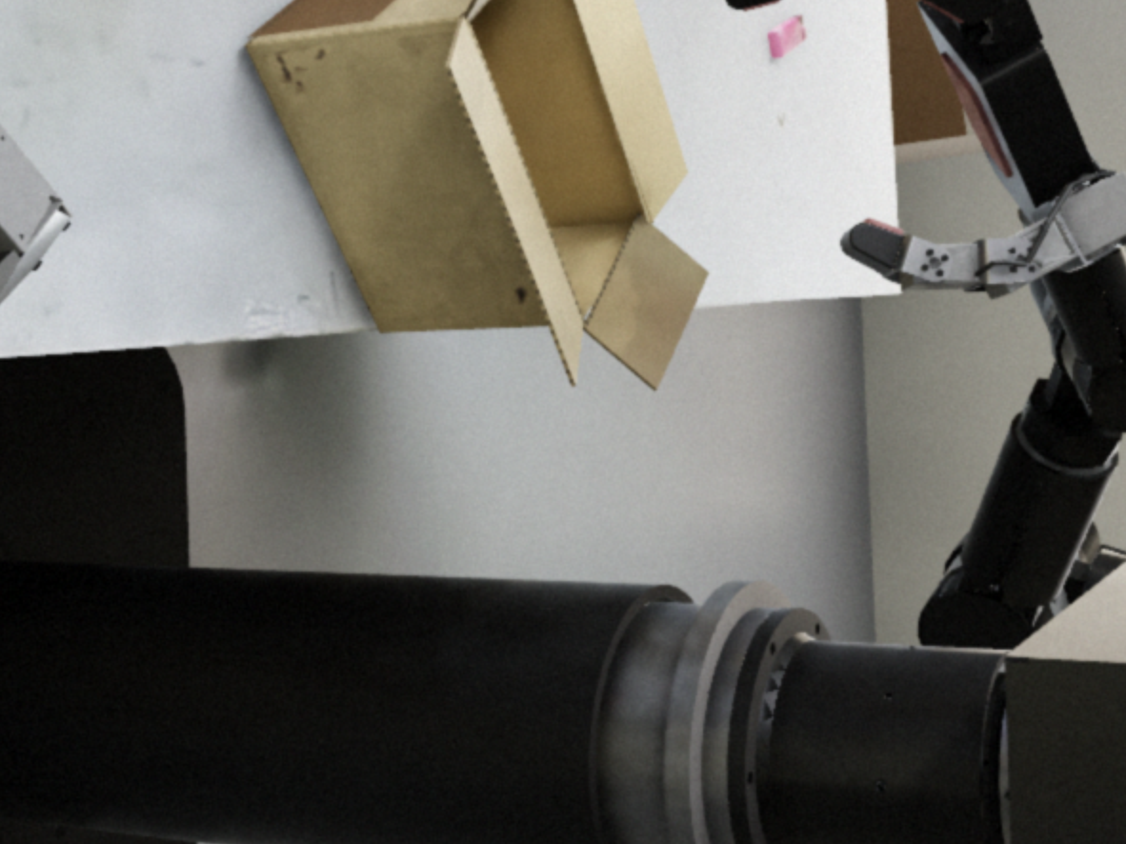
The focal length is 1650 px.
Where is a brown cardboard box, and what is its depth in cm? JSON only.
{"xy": [404, 120], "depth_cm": 85.4}
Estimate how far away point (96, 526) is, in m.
1.30
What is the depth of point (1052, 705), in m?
0.69
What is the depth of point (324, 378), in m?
2.21
